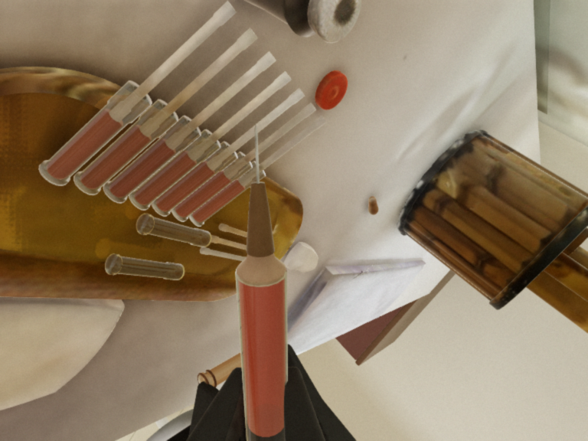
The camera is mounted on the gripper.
measured depth of the filled vial at (181, 131)	5.2 inches
the red filled syringe at (263, 269) depth value	2.9 inches
closer: the folded pale lilac towel at (341, 302) or the transparent grey tube at (117, 262)	the transparent grey tube
camera proximity pixel (221, 113) vs pixel (487, 109)	pixel (221, 113)
camera distance difference pixel (445, 206) vs pixel (249, 60)	9.3 inches
sensor-to-pixel (369, 14) distance	7.5 inches
